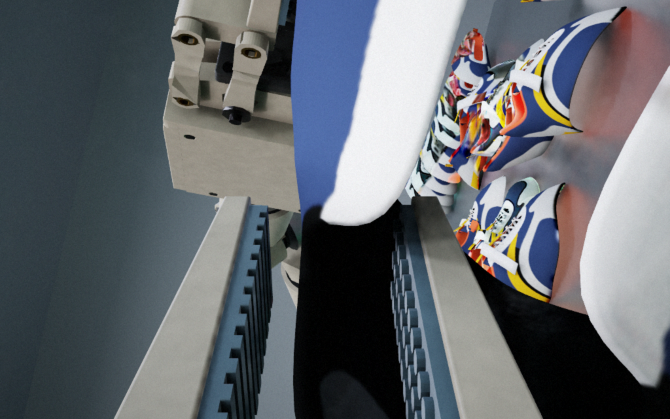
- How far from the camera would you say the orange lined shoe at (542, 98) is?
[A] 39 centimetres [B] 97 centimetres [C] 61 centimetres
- B
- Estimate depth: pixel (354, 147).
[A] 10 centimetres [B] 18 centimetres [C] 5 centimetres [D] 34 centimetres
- A
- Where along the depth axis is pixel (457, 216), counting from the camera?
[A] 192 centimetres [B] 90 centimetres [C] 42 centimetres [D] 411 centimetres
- A
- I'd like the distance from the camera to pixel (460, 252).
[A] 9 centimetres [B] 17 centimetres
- A
